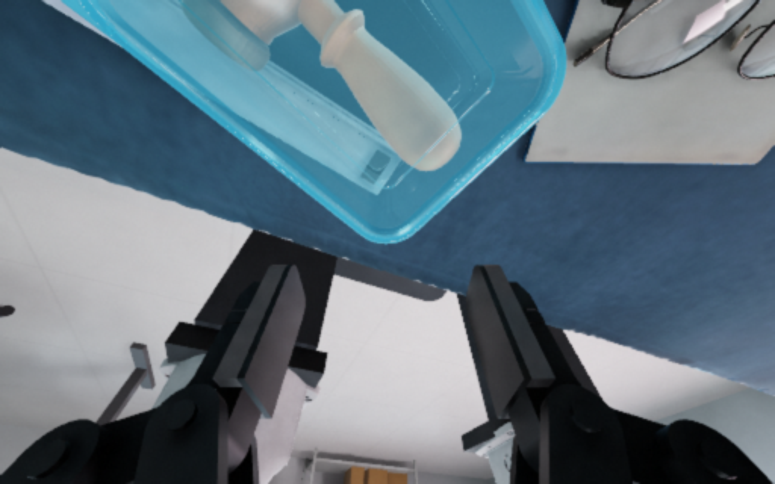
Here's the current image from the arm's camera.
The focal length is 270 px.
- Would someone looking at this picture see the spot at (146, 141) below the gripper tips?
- No
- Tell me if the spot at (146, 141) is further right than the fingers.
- No
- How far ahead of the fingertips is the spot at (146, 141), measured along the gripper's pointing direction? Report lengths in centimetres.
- 11.8 cm
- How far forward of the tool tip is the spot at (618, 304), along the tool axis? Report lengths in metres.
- 0.118 m
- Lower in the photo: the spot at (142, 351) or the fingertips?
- The spot at (142, 351)
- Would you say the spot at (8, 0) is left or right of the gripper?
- Left
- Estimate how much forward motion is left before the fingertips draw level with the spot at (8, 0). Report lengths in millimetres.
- 117 mm
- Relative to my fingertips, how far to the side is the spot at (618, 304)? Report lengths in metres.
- Right 0.239 m
